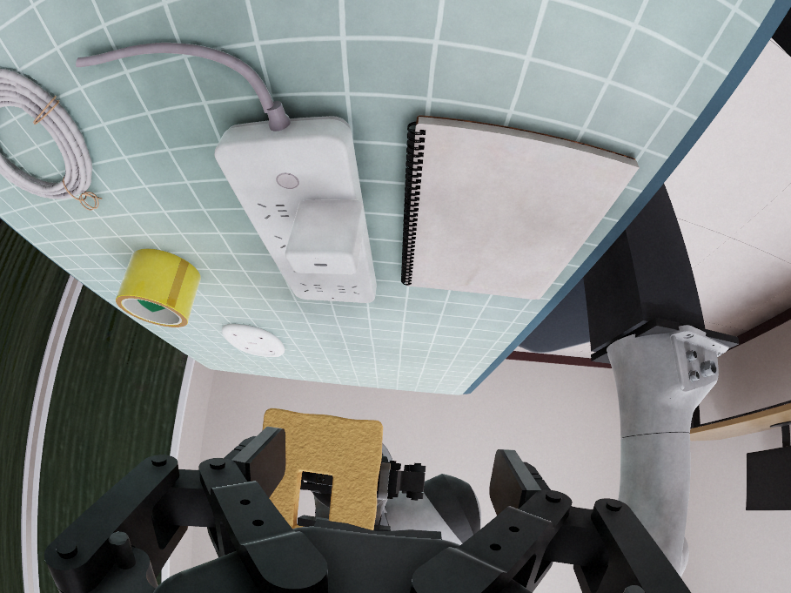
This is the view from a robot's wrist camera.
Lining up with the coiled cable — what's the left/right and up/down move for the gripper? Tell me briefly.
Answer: 25.4 cm to the left and 21.2 cm up, roughly.
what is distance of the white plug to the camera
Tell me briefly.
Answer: Its depth is about 22.7 cm.
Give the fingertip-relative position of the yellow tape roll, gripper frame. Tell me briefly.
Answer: The move is 25.7 cm to the left, 7.9 cm up and 21.9 cm forward.
